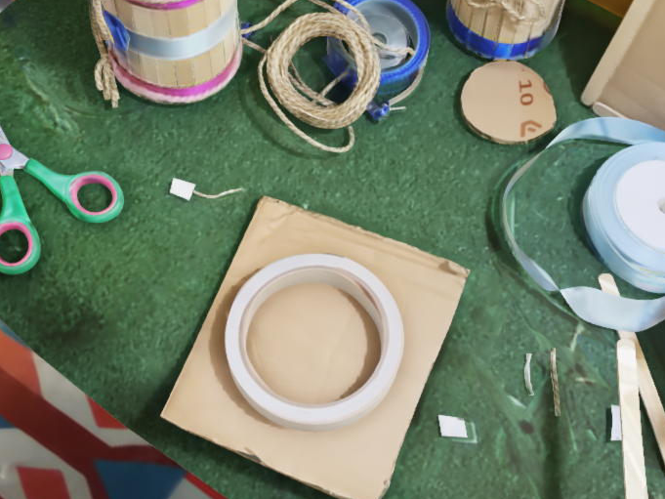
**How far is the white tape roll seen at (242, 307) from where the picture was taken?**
581 mm

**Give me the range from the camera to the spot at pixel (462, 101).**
659 mm

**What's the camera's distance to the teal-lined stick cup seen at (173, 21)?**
579 mm

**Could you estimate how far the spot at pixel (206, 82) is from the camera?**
642 mm

